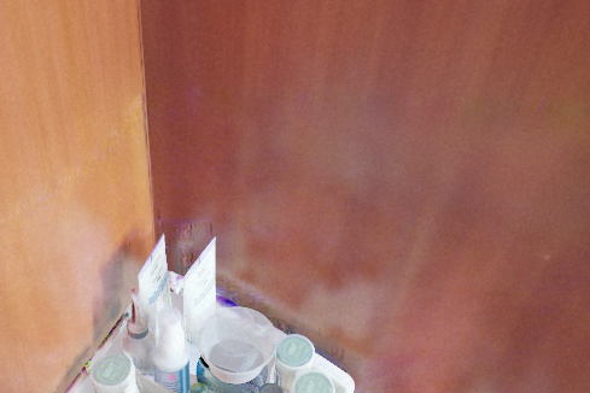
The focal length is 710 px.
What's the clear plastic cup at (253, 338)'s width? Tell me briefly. 61 millimeters, roughly.
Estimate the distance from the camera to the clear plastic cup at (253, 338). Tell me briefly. 547 millimeters.
